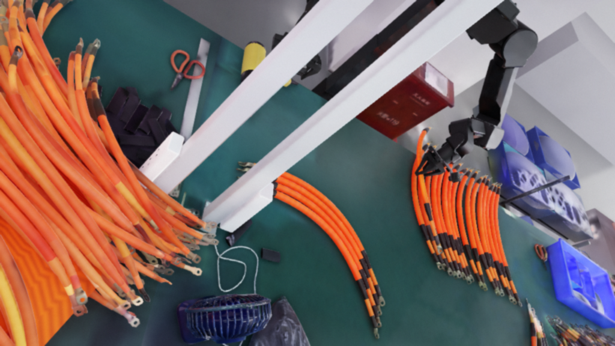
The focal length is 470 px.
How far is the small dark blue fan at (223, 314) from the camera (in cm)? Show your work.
Physical size ~ 8.7 cm
Edge pixels: (223, 295), (225, 343)
Size in the image = sqrt((225 - 223)**2 + (343 - 295)**2) = 48 px
Distance = focal length * physical size / size in the image = 470 * 8.7 / 48 = 85.2 cm
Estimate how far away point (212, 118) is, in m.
0.819
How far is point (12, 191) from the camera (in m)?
0.689
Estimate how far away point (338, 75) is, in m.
1.854
